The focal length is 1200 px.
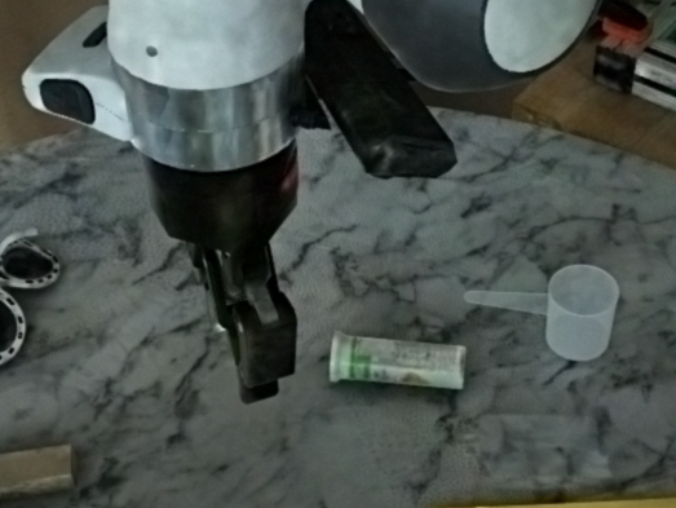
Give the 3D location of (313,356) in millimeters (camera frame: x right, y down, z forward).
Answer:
(-17, 70, 828)

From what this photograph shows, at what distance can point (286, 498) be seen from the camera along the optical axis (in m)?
0.749

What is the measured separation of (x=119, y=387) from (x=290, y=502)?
0.152 metres

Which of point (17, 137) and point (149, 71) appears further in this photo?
point (17, 137)

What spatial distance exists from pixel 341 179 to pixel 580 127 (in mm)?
223

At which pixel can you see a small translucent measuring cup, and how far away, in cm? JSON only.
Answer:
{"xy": [586, 335], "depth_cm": 79.0}

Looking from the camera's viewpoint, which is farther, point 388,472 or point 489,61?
point 388,472

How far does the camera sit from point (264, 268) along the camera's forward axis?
59.7 centimetres

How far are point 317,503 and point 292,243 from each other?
230mm

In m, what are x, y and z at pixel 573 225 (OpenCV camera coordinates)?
(0.178, -0.022, 0.904)

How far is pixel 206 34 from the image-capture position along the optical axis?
1.623 ft

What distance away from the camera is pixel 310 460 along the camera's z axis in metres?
0.768

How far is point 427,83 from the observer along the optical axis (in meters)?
0.486

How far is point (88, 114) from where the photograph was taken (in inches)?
21.91

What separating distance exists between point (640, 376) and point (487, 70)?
398mm

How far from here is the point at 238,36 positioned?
0.500 meters

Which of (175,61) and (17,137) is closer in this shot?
(175,61)

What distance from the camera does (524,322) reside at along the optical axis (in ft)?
2.753
